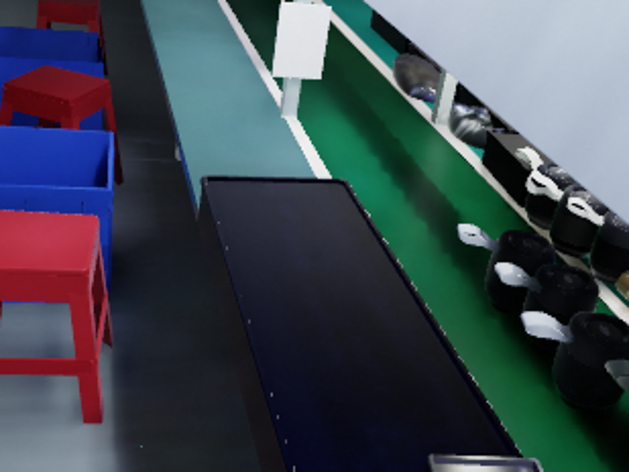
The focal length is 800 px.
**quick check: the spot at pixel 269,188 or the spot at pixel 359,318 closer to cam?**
spot at pixel 359,318

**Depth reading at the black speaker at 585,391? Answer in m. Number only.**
1.26

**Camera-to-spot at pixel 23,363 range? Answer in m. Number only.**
2.06

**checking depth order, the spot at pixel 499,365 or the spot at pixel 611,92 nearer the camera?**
spot at pixel 611,92

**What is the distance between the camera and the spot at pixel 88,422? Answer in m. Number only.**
2.16

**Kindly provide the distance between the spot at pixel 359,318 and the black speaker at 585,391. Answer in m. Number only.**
0.38

